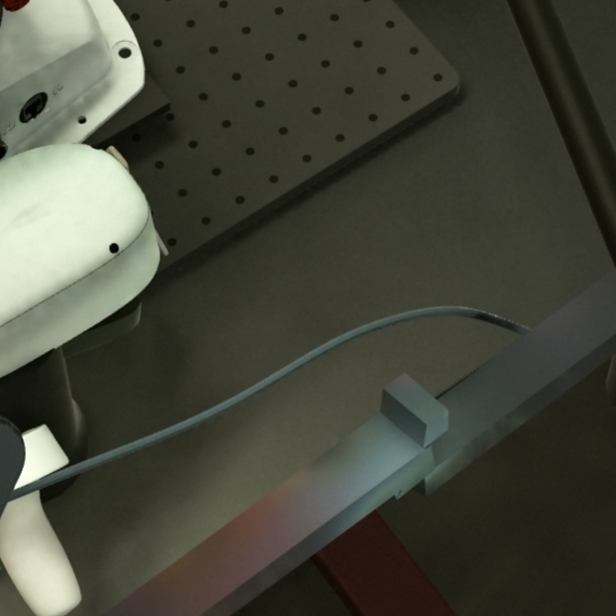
Question: Let me know the depth of the headset seen at (x=60, y=247). Measure in m.
Answer: Approximately 1.57 m.

Question: How far away does the spot at pixel (x=394, y=294) sit from the point where this was shot, in m?
Answer: Approximately 1.80 m.

Question: Which is closest to the camera between the spot at pixel (x=339, y=604) and the spot at pixel (x=101, y=220)?
Answer: The spot at pixel (x=101, y=220).

Question: Camera-to-spot at pixel (x=585, y=34) range, in m?
Answer: Approximately 1.89 m.

Question: Could you estimate how far the spot at pixel (x=554, y=138) is from the camera, in m?
Answer: Approximately 1.86 m.

Question: Can you tell how far the spot at pixel (x=340, y=438) is from the camera, in m?
Answer: Approximately 1.75 m.

Question: Please estimate how far the spot at pixel (x=394, y=294) lies from the headset seen at (x=60, y=247). Measure in m.
Answer: Approximately 0.30 m.

